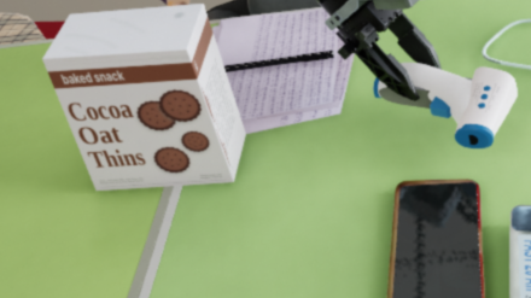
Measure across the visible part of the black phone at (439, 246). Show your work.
Physical size: about 7.7 cm
Edge pixels: (391, 246), (482, 246)
Size in pixels = 482 - 391 = 91 px
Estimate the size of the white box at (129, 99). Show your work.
Physical size: about 16.0 cm
Edge pixels: (61, 105), (231, 91)
Size in pixels = sqrt((231 - 61)^2 + (105 - 91)^2) = 171 px
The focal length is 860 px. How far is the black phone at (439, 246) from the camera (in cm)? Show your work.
Depth = focal length * physical size / size in pixels = 860 * 7.7 / 91 = 72.8 cm
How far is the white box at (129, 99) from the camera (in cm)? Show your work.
Depth = focal length * physical size / size in pixels = 860 * 16.0 / 171 = 80.5 cm
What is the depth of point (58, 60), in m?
0.77
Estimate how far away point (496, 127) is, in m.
0.78
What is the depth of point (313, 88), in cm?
94.4
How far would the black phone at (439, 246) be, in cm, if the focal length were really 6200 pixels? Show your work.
Depth = focal length * physical size / size in pixels = 6200 * 7.7 / 91 = 524.6 cm
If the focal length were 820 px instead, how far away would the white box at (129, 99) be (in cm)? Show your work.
Depth = focal length * physical size / size in pixels = 820 * 16.0 / 171 = 76.7 cm
